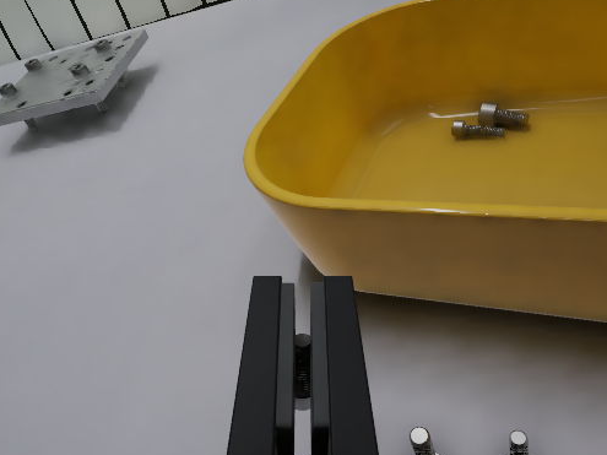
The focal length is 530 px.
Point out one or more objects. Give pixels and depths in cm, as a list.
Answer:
- silver metal mounting board (36, 90): 45.4 cm
- silver screw (486, 118): 27.7 cm
- thin screw (461, 125): 27.9 cm

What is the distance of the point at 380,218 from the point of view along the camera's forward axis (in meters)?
0.173

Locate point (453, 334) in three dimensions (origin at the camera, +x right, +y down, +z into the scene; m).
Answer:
(0.057, 0.041, 0.204)

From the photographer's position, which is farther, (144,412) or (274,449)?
(144,412)

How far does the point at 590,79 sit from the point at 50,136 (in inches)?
16.19

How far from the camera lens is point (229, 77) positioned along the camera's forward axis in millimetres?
442

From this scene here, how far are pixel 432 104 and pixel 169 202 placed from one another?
0.168 m

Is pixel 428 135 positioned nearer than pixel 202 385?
No

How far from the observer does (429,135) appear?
29.5cm

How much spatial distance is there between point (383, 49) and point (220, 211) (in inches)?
5.05

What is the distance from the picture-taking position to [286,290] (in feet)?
0.400

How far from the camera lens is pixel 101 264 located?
304 millimetres

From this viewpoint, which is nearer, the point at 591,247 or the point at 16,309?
the point at 591,247

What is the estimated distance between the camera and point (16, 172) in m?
0.429

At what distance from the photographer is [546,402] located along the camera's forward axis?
17.5 cm

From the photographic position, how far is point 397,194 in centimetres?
26.6

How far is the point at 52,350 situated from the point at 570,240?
0.236 m

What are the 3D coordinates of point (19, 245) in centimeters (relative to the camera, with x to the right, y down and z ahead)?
(-18.4, 1.2, 34.5)
